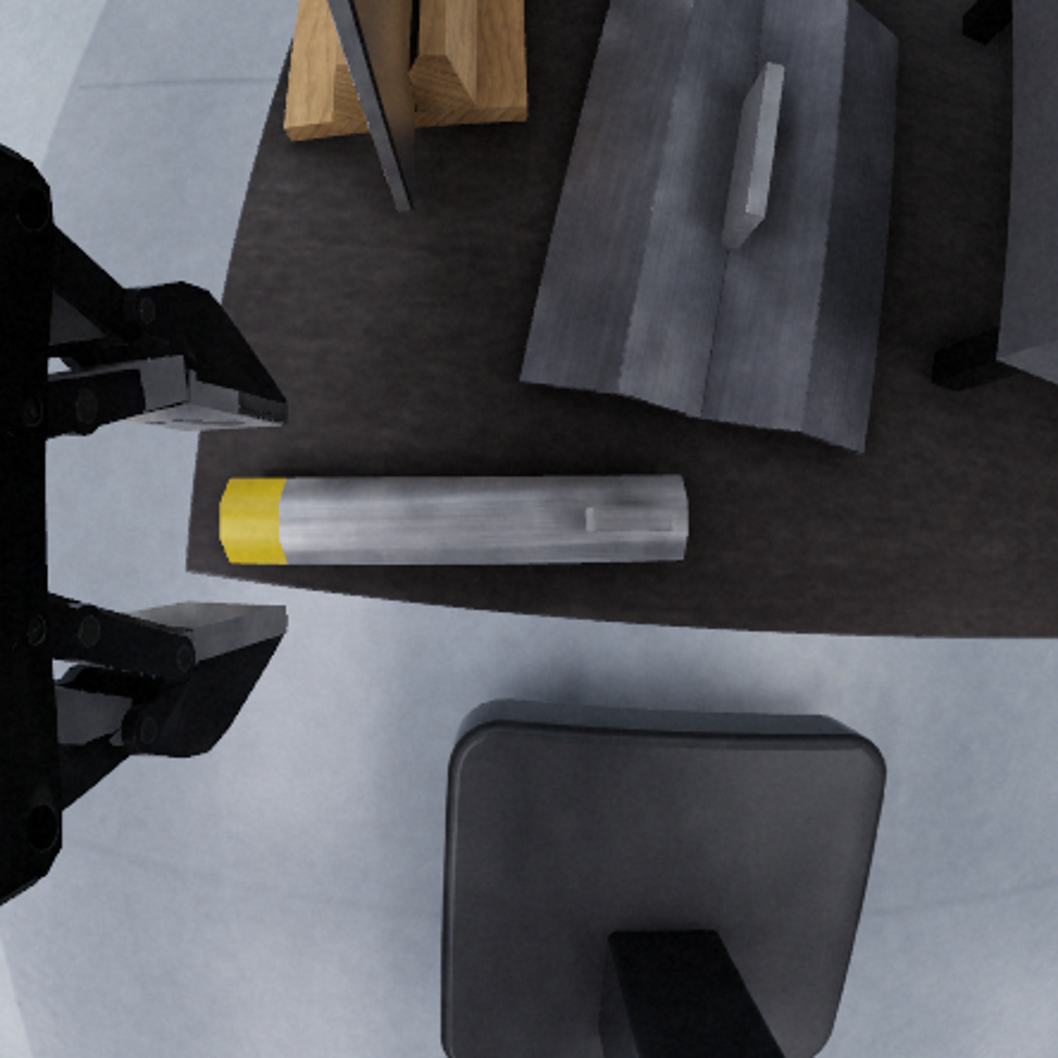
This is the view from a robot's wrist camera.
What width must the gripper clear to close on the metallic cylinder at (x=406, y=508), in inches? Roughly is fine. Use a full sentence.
The real width of the metallic cylinder at (x=406, y=508) is roughly 1 inch.
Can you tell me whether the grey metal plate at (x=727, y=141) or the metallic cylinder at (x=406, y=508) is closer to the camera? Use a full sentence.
In this photo, of the grey metal plate at (x=727, y=141) and the metallic cylinder at (x=406, y=508), the one closer to the camera is the metallic cylinder.
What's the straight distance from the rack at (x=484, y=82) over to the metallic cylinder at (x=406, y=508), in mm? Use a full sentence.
In the real scene, the rack at (x=484, y=82) and the metallic cylinder at (x=406, y=508) are separated by 139 millimeters, point to point.
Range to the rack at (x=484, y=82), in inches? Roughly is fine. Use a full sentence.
In this image, the depth of the rack at (x=484, y=82) is roughly 9 inches.
